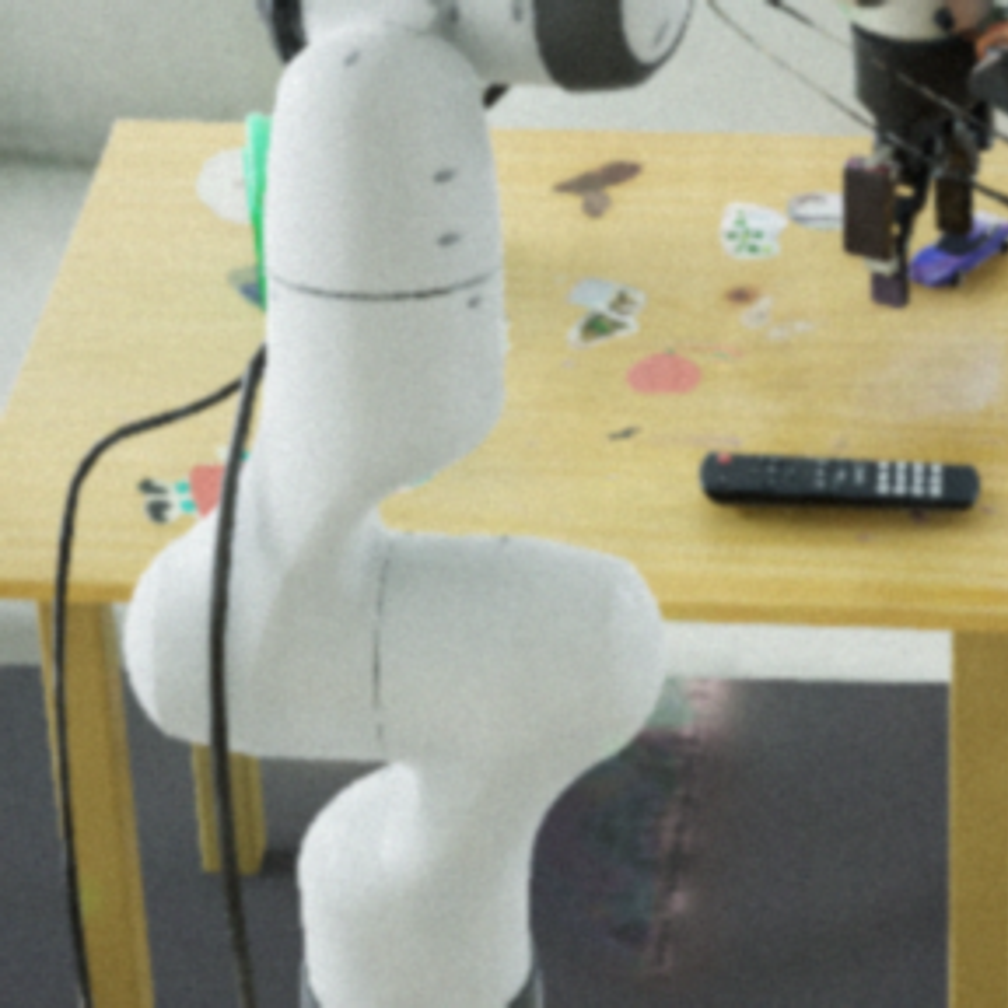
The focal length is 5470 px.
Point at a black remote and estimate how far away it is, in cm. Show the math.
Position in the image: (806, 484)
Edges: (700, 478), (979, 483)
Size in pixels = sqrt((979 - 700)^2 + (483 - 478)^2) = 279 px
Real size: about 15.3 cm
Distance from the camera = focal length * real size / size in pixels = 5470 * 15.3 / 279 = 300.0 cm
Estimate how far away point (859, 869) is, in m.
3.585
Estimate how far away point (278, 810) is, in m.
3.642
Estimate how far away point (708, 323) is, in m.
3.165
